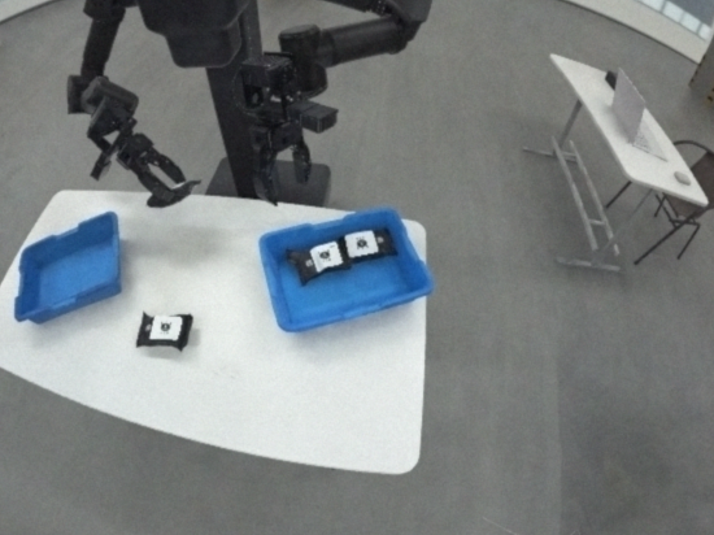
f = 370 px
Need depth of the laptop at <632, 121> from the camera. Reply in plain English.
About 129.1 centimetres from the camera.
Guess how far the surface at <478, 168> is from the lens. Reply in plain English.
223.6 centimetres or so.
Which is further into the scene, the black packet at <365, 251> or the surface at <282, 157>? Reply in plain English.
The surface at <282, 157>, it's more distant.
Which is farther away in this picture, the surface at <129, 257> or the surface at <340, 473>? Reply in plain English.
The surface at <340, 473>, by depth.
